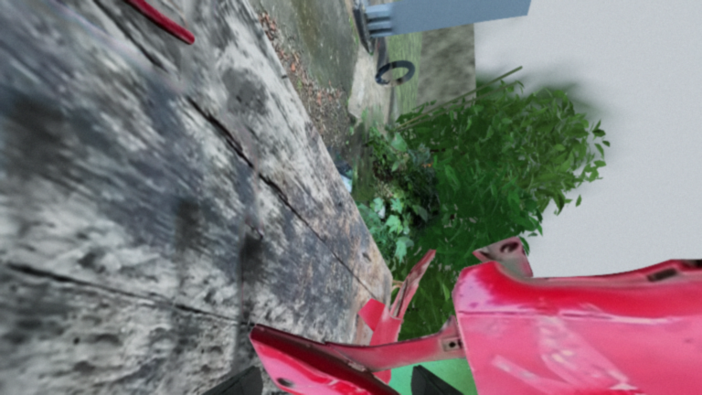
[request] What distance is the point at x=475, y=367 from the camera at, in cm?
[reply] 26.0 centimeters
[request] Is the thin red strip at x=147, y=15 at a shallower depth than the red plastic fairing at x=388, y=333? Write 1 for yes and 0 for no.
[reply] 1
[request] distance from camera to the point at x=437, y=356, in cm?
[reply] 26.7 centimeters
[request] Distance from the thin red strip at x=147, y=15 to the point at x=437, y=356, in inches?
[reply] 13.2 inches
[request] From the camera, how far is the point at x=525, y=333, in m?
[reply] 0.225 meters
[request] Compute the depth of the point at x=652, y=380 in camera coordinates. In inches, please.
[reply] 7.3 inches
